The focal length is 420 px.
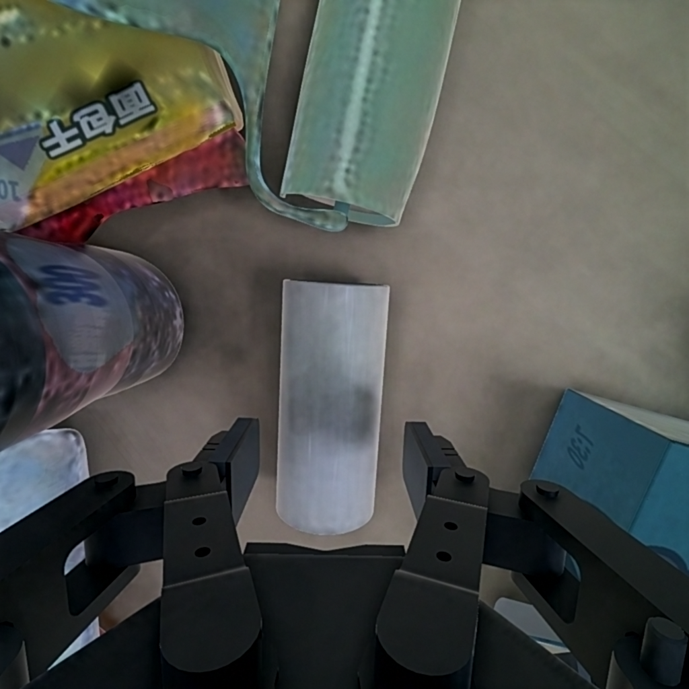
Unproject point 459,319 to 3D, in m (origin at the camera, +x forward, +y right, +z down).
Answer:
(0.198, 0.054, -0.012)

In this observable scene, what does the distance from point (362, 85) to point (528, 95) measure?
91 millimetres

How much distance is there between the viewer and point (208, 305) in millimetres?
196

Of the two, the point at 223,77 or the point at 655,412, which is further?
the point at 655,412

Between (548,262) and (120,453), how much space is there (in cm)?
22.5

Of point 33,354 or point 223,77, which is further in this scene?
point 223,77

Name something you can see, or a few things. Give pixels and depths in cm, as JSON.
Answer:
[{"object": "green lint roller", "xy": [356, 63], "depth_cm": 13.5}, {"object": "white paper roll", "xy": [321, 344], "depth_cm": 15.6}]

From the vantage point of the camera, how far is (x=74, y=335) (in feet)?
0.368

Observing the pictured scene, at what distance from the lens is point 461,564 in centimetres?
6.8

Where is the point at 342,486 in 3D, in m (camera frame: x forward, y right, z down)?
(0.166, -0.001, 0.056)

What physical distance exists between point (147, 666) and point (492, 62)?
225mm

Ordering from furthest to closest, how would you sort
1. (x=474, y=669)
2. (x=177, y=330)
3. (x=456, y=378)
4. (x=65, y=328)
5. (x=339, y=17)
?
1. (x=456, y=378)
2. (x=177, y=330)
3. (x=339, y=17)
4. (x=65, y=328)
5. (x=474, y=669)

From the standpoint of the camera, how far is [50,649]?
0.079m

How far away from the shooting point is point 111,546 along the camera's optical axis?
0.317ft

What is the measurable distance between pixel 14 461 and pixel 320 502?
4.68 inches

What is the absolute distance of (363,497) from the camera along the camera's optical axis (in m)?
0.173

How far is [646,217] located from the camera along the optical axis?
19.1 cm

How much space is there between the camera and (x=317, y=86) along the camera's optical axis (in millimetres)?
141
